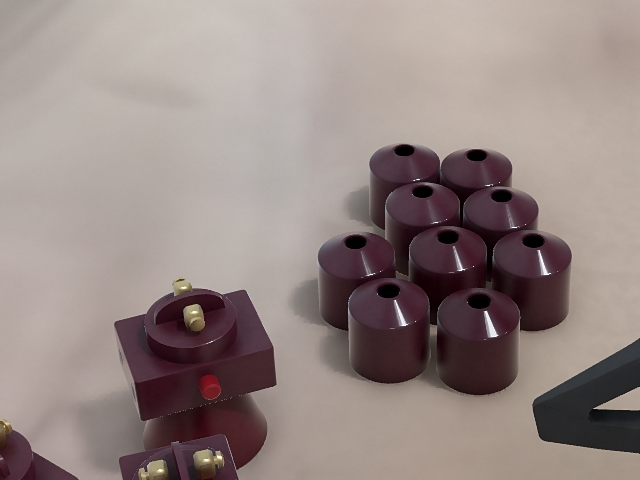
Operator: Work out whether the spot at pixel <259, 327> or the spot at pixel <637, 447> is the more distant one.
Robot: spot at pixel <259, 327>
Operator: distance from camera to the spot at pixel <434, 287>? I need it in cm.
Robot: 53.9
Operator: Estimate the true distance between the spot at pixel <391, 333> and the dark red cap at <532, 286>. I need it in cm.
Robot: 5.9
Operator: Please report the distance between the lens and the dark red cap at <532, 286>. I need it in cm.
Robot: 53.2
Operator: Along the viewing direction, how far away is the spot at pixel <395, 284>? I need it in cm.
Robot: 52.1
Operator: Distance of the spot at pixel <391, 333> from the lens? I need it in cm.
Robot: 51.1
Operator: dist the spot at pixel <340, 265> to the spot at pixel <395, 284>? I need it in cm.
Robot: 2.6
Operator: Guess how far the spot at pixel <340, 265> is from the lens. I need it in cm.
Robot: 53.7
